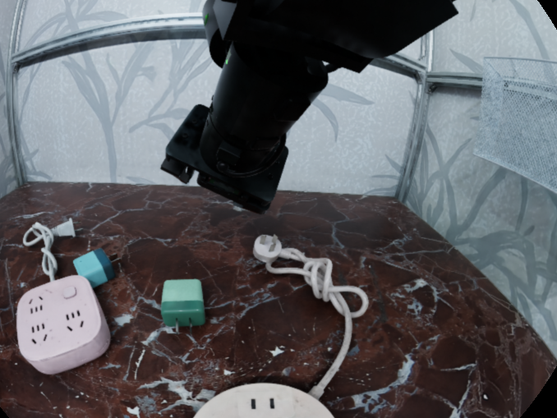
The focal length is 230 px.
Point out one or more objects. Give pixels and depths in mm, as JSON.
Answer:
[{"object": "blue plug", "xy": [100, 272], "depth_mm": 204}, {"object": "beige round power strip cord", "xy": [337, 365], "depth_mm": 163}, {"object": "green plug", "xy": [186, 298], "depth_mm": 198}, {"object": "knotted white cord", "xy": [68, 229], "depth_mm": 253}, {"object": "white mesh basket", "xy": [484, 102], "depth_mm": 258}, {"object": "pink square power strip", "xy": [52, 316], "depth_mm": 123}]

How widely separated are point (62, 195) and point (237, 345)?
518mm

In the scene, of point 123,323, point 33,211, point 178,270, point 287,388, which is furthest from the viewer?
point 33,211

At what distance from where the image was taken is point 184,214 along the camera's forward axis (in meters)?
0.389

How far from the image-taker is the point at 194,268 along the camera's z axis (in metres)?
0.274

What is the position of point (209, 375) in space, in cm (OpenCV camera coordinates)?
(-5.6, 14.2, 15.6)

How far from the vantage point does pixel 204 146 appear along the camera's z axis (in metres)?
0.169

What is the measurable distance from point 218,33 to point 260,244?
0.240m

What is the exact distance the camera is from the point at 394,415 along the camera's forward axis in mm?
127

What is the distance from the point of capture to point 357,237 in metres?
0.393

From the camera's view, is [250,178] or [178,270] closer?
[250,178]

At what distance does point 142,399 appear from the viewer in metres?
0.118

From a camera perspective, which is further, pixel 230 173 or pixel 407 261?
pixel 407 261

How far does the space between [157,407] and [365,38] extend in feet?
0.872

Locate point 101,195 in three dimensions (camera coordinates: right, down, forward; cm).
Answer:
(-38.2, -2.4, 40.0)

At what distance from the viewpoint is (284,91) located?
0.100 m

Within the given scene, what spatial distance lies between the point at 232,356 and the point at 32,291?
0.732 feet

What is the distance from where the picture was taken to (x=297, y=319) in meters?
0.228
